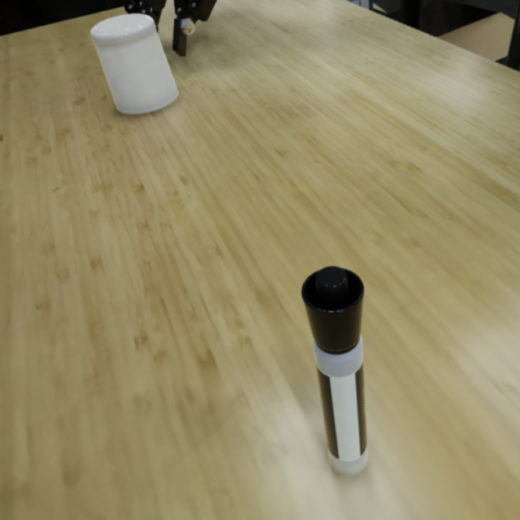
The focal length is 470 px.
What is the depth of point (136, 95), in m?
0.500
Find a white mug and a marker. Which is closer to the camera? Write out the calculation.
White mug: at (138, 73), depth: about 48.7 cm
Marker: at (350, 393), depth: about 16.3 cm
Depths: 16.3 < 48.7
Answer: marker
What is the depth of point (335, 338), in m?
0.140
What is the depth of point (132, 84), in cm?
49.2
